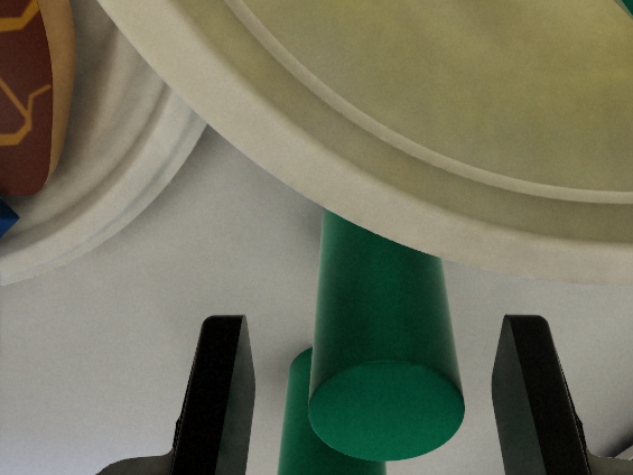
Does the end effector have to travel left to line up with the spot at pixel (260, 292)?
Yes
How far laterally do the gripper fingers have to travel to be aligned with the spot at pixel (38, 75)? No need to be exact.
0.06 metres left
Measured only along the gripper's pointing direction, how far away from the fingertips is the spot at pixel (38, 75)? No need to be exact.
0.03 metres
Would the tool's pointing direction hit within 0.02 metres of the spot at pixel (146, 130)?
No
If the end effector travels 0.092 metres straight along where it's pointed, does it stop short of the spot at pixel (260, 292)?
No
Advance the TCP 0.05 metres along its approach direction: would it remain short of the spot at pixel (146, 130)?
No
